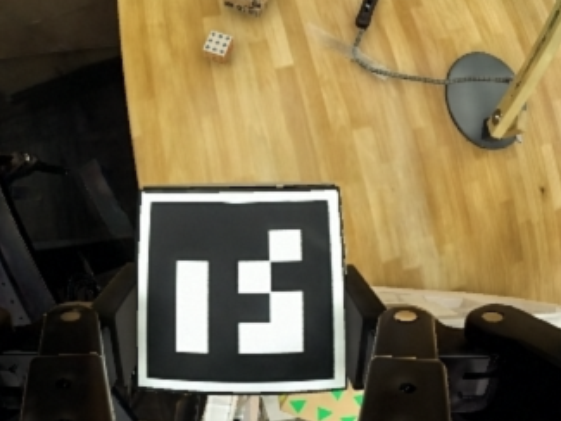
Prompt: How far away from the viewer does the spot at pixel 549,268 sit (m)? A rough figure will do.
Response: 0.51 m

Prompt: How far away does the spot at pixel 315,19 sit from the point where this was shot (m)? A rough figure will do.
Response: 0.49 m

Prompt: Let me check the distance from the spot at pixel 301,95 to the spot at pixel 94,161. Measure in m. A rough figure will do.
Response: 0.88 m

Prompt: Given the spot at pixel 94,161 and the spot at pixel 396,52, return the one closer to the camera.
Response: the spot at pixel 396,52

Prompt: how far between the spot at pixel 399,145 and the spot at pixel 315,19
Measure in m. A rough figure will do.
Response: 0.21 m

Prompt: How far do you reckon the spot at pixel 549,268 is from the spot at pixel 401,131 (m)? A rough figure will do.
Response: 0.33 m

Prompt: How far does the camera sit from the spot at pixel 399,145 (m)? A rough figure will do.
Response: 0.49 m

